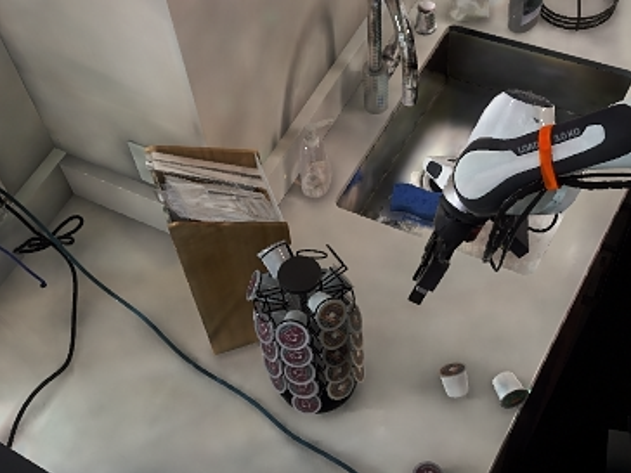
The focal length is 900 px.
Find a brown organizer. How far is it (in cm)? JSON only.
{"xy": [219, 285], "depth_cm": 149.2}
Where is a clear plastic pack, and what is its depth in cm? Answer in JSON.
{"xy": [210, 203], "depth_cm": 138.4}
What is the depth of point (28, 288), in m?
1.84
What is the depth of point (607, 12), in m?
1.92
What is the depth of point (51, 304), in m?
1.81
